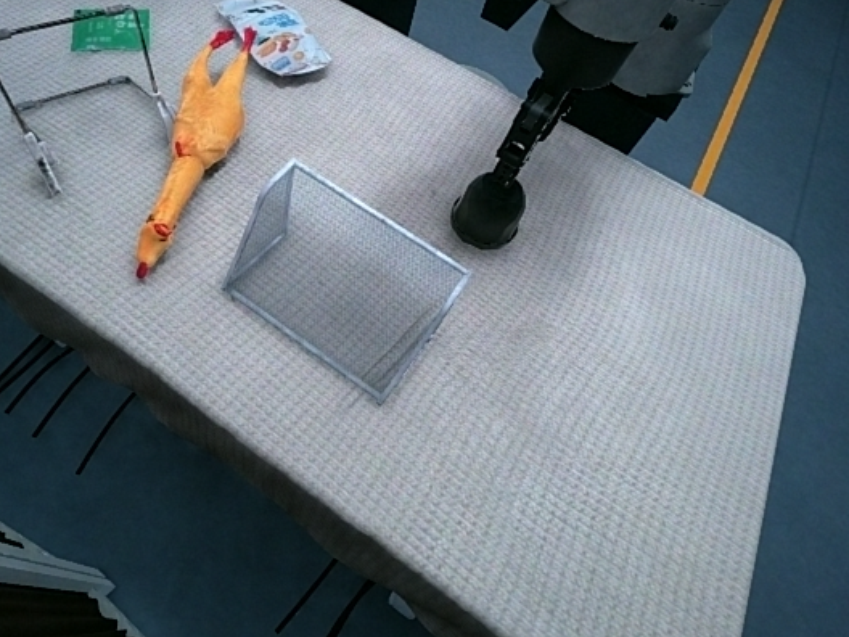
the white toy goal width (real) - 7.8 inches
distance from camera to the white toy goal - 18.6 inches
